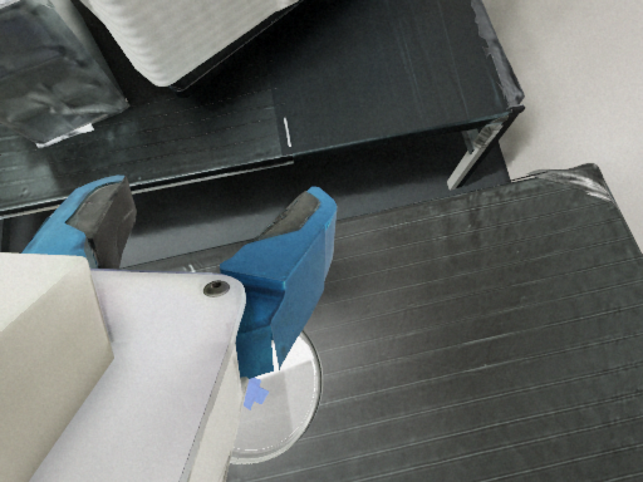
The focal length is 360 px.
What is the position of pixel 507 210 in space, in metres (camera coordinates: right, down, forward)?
(0.144, -0.024, 0.275)

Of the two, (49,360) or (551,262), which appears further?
(551,262)

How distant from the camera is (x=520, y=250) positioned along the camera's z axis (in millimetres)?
266

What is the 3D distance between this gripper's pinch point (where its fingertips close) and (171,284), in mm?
104

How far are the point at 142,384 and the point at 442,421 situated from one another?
21.8cm

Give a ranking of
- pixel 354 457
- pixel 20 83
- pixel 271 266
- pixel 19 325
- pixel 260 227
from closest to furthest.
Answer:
pixel 19 325 < pixel 271 266 < pixel 354 457 < pixel 20 83 < pixel 260 227

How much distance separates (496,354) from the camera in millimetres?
246

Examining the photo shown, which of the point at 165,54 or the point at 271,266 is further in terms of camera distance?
the point at 165,54

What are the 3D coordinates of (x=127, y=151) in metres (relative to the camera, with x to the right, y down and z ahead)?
(-0.167, -0.077, 0.307)

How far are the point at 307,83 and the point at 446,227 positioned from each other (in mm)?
176

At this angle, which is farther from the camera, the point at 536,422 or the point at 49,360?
the point at 536,422

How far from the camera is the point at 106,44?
1.114 ft

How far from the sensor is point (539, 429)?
0.762 ft

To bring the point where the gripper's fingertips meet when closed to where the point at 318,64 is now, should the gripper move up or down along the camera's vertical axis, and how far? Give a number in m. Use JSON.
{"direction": "up", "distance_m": 0.136}

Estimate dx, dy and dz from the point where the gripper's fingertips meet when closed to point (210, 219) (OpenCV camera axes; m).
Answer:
(-0.086, -0.003, 0.249)

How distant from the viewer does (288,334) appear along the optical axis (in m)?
0.119

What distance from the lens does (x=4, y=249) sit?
444 millimetres

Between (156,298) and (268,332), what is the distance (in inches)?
1.29

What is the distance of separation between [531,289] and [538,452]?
0.105 m

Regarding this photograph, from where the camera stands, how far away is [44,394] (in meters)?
0.061

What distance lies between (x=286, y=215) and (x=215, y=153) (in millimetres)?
178

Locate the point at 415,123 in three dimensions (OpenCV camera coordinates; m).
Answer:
(0.079, -0.099, 0.302)

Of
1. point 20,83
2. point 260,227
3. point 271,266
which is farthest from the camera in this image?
point 260,227

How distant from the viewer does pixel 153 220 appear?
45.4 centimetres

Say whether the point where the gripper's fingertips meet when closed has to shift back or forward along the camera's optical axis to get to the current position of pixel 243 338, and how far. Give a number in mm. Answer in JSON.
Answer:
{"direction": "back", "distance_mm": 99}

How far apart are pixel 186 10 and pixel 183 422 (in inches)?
10.08

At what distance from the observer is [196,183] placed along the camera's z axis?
18.36 inches
